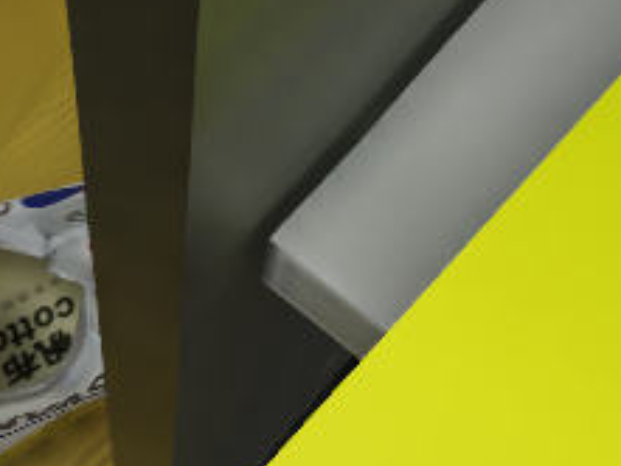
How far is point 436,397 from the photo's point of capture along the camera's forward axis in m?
0.14

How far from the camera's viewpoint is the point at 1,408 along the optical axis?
447mm

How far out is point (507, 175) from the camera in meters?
0.20

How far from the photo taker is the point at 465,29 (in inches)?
8.06

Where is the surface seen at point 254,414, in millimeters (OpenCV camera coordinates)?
(-12, 39, 301)

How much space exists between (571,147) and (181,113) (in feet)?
0.14

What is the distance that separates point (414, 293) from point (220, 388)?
68 millimetres

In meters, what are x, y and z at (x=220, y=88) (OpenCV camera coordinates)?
(-0.008, -0.013, 0.133)

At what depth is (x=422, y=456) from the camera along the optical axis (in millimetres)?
136

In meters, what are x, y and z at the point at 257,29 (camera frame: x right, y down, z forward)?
(-0.005, -0.019, 0.133)

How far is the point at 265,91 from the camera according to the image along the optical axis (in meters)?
0.15

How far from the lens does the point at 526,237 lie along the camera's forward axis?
0.481ft

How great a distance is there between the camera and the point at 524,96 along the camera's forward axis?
201 millimetres

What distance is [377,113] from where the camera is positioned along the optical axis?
20.7 cm

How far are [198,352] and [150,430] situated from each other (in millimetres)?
39
